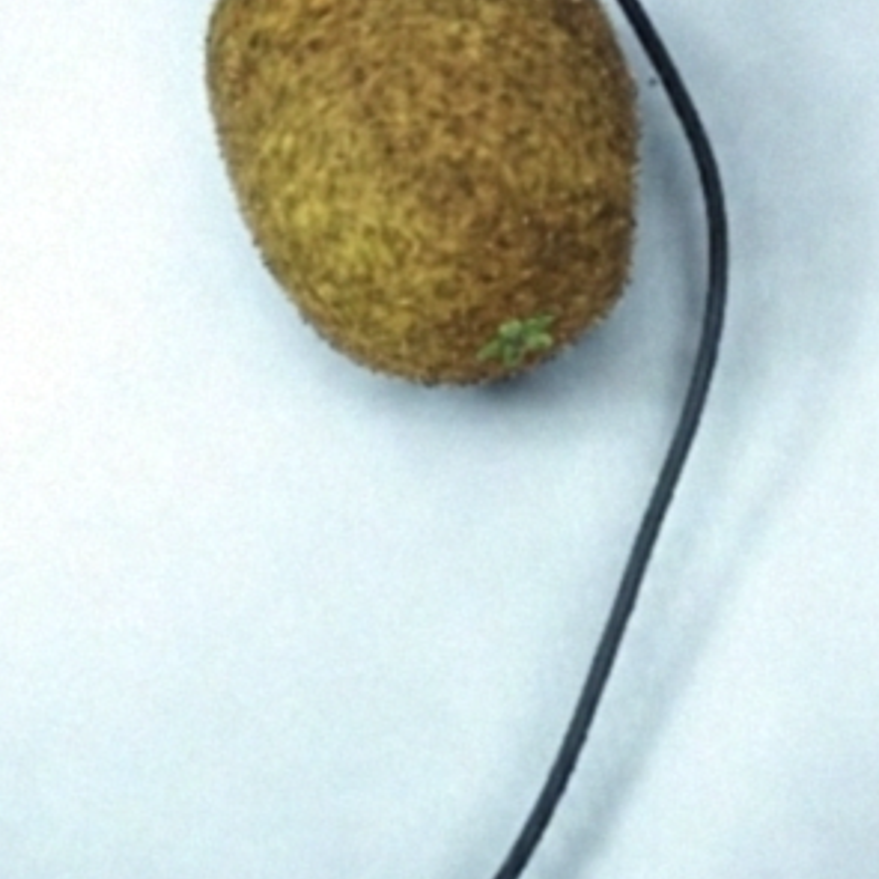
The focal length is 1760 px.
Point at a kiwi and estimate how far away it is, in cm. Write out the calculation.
Location: (347, 135)
Endpoints: (232, 186), (625, 55)
Apparent size = sqrt((625 - 232)^2 + (186 - 55)^2) = 414 px
True size ≈ 5.3 cm
Depth = focal length * true size / apparent size = 1760 * 5.3 / 414 = 22.5 cm
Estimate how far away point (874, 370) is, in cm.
24.6
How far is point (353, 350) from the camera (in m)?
0.227
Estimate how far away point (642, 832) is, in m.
0.222
